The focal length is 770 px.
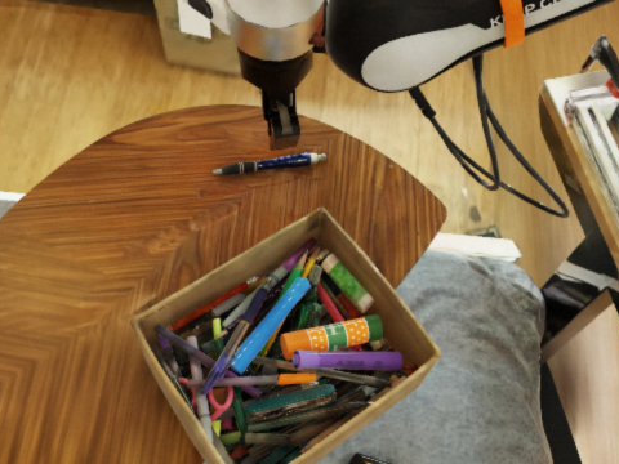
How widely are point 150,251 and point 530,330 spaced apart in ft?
2.650

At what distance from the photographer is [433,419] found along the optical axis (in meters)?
1.297

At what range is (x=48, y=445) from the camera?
2.616 ft

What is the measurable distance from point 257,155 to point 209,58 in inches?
50.61

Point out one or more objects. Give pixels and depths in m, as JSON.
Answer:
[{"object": "purple broad marker", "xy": [366, 361], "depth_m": 0.779}, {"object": "orange glue stick", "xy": [319, 337], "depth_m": 0.774}, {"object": "red pencil", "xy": [209, 307], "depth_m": 0.813}]

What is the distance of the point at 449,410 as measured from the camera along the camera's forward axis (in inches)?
51.45

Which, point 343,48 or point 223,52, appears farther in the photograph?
point 223,52

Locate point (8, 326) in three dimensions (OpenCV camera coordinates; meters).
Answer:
(-0.324, 0.102, 0.851)

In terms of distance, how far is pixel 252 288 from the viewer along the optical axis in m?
0.834

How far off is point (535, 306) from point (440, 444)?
0.349 meters

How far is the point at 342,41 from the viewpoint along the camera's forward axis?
57.1 cm

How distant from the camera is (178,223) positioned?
0.918 metres

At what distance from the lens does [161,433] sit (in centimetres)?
80.9

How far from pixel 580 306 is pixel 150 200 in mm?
834

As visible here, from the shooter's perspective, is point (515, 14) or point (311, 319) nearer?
point (515, 14)

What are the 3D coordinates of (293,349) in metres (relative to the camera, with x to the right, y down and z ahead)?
(-0.016, 0.117, 0.766)

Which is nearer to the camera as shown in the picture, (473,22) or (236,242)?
(473,22)

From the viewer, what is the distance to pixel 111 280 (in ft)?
2.892
